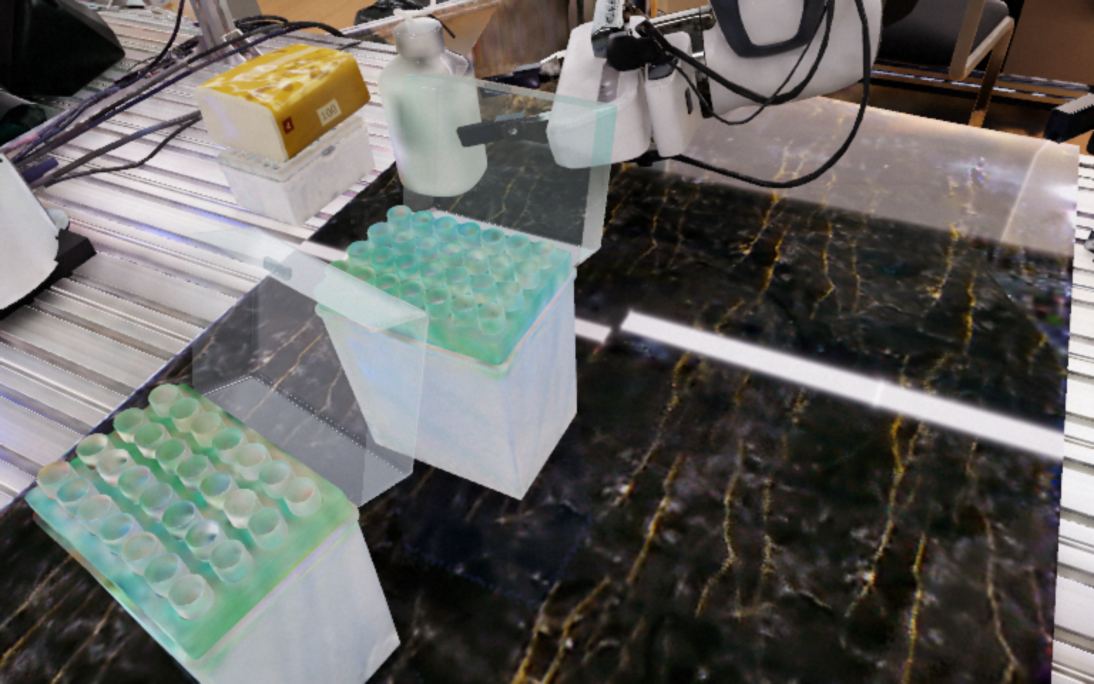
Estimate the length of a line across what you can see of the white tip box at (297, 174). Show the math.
Physical size ≈ 13.6 cm
Edges: (230, 189), (372, 158)
Size in pixels = √((372 − 230)² + (189 − 158)²) = 145 px
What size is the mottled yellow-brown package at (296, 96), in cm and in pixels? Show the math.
Physical size ≈ 14.6 cm
Edges: (211, 138), (358, 67)
Size in pixels = √((358 − 211)² + (138 − 67)²) = 163 px
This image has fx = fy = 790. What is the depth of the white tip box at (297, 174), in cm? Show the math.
Depth = focal length × physical size ÷ size in pixels = 790 × 13.6 ÷ 145 = 74.1 cm
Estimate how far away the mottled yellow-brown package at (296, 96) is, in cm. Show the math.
Depth = focal length × physical size ÷ size in pixels = 790 × 14.6 ÷ 163 = 70.8 cm
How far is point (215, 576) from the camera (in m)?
0.310
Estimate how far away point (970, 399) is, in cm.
52.2
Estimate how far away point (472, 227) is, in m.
0.456
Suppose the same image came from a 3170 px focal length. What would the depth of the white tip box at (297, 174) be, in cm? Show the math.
Depth = focal length × physical size ÷ size in pixels = 3170 × 13.6 ÷ 145 = 297.3 cm
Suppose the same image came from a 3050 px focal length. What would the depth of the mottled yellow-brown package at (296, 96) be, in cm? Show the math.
Depth = focal length × physical size ÷ size in pixels = 3050 × 14.6 ÷ 163 = 273.2 cm
